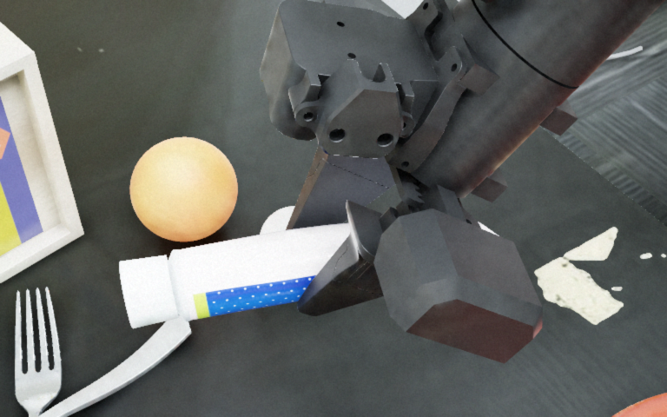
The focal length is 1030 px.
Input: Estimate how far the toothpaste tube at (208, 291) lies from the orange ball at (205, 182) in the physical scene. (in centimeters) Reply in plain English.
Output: The straight-line distance between the orange ball at (205, 182) and the toothpaste tube at (208, 291) is 13.7 cm.
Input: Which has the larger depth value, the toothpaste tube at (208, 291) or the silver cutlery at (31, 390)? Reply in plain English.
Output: Seen from the camera, of the toothpaste tube at (208, 291) and the silver cutlery at (31, 390) the further one is the silver cutlery.
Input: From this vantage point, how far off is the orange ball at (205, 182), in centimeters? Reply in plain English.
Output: The distance from the camera to the orange ball at (205, 182) is 57.7 cm.
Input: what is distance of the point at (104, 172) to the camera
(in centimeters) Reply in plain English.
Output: Relative to the camera, the point at (104, 172) sits at a depth of 66.0 cm.
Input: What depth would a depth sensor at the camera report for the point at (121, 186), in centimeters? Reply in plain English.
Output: The depth of the point at (121, 186) is 65.1 cm.
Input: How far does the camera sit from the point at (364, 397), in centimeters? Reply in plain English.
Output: The distance from the camera to the point at (364, 397) comes out to 53.8 cm.
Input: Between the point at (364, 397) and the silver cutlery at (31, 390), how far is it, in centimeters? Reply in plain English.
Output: The actual distance between the silver cutlery at (31, 390) and the point at (364, 397) is close to 17.5 cm.
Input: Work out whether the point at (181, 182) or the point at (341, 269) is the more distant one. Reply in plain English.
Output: Comparing the point at (181, 182) with the point at (341, 269), the object at greater depth is the point at (181, 182).
